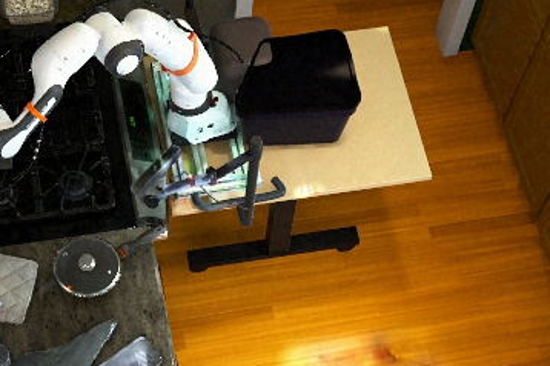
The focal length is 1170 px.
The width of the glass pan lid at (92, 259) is 0.6 ft.
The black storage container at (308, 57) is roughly 1.1 ft across.
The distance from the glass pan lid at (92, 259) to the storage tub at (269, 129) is 2.4 ft.
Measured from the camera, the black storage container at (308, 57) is 12.1 ft away.
